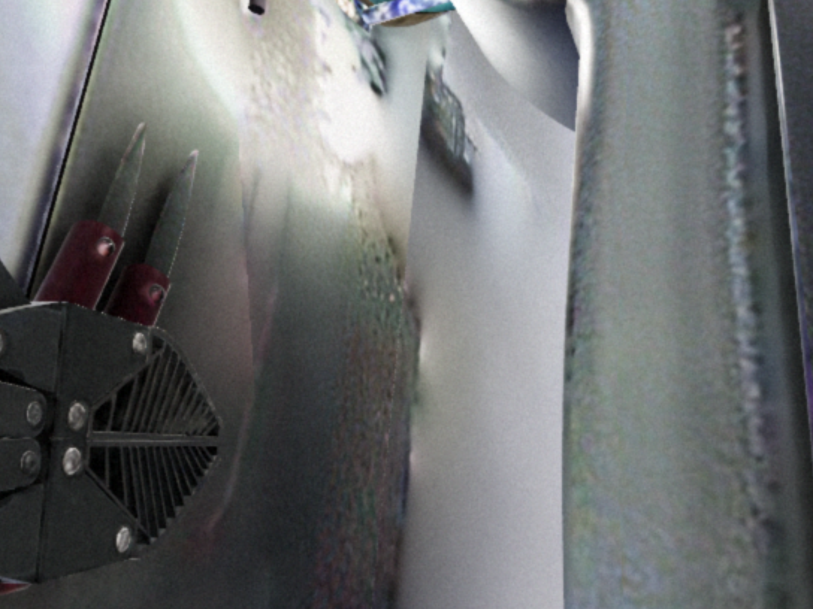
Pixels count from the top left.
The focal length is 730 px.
L/R of the spot at x=369, y=188 w.r.t. gripper: Right.
the spot at x=369, y=188 forward offset from fingertips along the gripper's pointing direction: 5 inches.
the spot at x=190, y=309 forward separation from fingertips along the gripper's pointing direction: 1 inch.
